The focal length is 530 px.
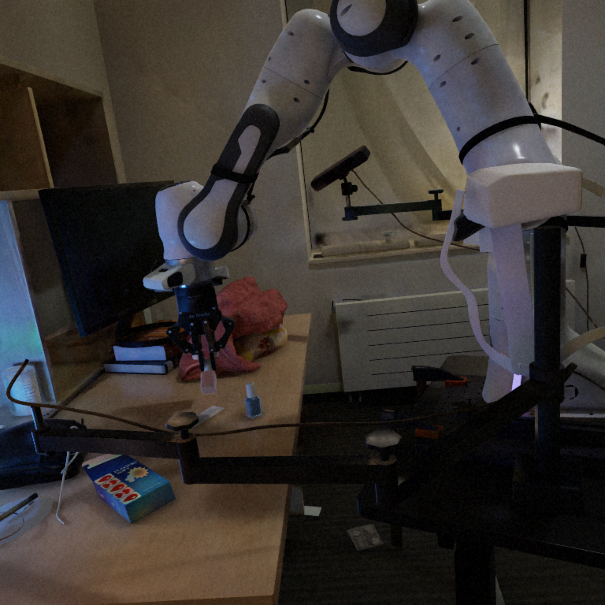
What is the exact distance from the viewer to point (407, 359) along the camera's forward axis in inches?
107.16

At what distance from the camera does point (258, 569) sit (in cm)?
63.8

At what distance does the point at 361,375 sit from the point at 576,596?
144.1cm

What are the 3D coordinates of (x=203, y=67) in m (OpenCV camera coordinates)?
(-0.465, -1.105, 2.498)

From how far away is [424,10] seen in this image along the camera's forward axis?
0.74 m

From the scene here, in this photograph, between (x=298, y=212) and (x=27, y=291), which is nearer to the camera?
(x=27, y=291)

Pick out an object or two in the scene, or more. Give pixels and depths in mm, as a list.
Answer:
- clear oval sheet [11, 532]: 757 mm
- book [154, 366]: 1351 mm
- rolled towel [395, 246]: 2663 mm

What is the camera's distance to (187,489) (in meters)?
0.82

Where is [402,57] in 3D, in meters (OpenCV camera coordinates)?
(0.149, -0.365, 0.790)

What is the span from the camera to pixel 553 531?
0.62 metres

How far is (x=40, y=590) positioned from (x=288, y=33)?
83.1 cm

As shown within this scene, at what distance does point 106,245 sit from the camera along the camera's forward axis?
1.27 m

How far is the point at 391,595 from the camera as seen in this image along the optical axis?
1.52 metres

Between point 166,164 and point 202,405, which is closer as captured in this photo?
point 202,405

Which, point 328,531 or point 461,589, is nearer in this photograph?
point 461,589

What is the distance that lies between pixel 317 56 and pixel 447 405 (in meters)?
0.62

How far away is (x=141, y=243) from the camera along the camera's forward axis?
1.41 meters

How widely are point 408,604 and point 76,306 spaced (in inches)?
47.13
